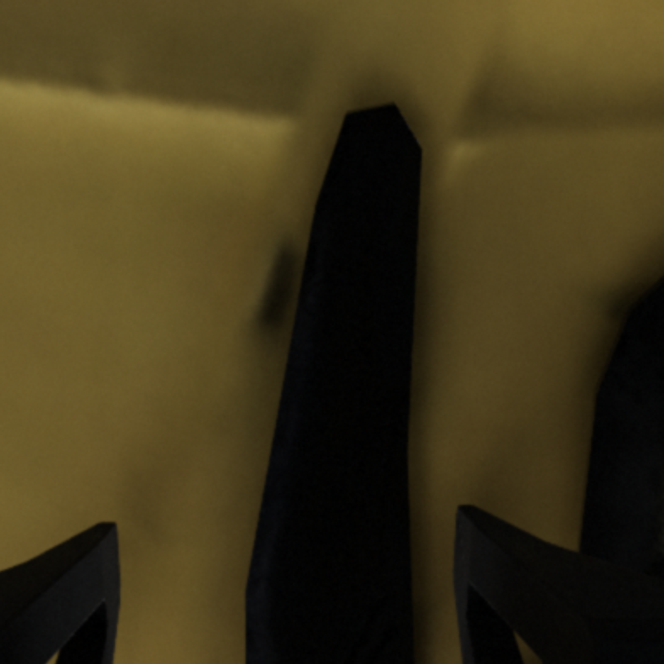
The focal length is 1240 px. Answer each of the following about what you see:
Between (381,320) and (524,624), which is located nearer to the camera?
(524,624)

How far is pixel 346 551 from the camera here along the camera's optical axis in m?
0.202

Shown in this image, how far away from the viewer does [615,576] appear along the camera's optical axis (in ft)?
0.476

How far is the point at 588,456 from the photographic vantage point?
0.198m

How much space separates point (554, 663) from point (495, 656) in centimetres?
4.6

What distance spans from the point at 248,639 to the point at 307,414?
0.045 meters

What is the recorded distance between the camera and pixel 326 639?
0.208 metres

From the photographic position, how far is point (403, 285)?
0.187m

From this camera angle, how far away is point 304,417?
0.194 metres

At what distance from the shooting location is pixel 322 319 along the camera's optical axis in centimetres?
18.7

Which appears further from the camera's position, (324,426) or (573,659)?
(324,426)

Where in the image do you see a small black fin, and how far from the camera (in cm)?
(351, 327), 18.7 cm

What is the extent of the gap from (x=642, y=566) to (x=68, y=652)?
9.0cm

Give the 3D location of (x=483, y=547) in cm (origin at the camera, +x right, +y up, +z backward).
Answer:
(2.1, -3.0, -17.5)

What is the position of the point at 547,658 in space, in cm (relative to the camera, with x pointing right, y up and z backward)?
(2.4, -3.7, -14.1)

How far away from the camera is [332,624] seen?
0.679 feet

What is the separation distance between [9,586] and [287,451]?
5.8cm
